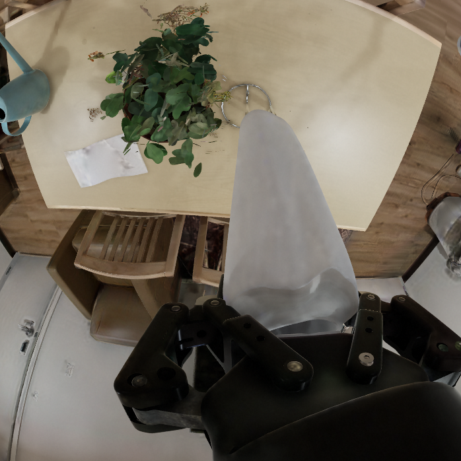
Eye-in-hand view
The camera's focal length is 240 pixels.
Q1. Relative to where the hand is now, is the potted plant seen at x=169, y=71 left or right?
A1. left

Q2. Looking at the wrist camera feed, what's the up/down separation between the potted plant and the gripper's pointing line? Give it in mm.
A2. up by 282

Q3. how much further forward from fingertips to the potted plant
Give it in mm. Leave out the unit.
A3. 280

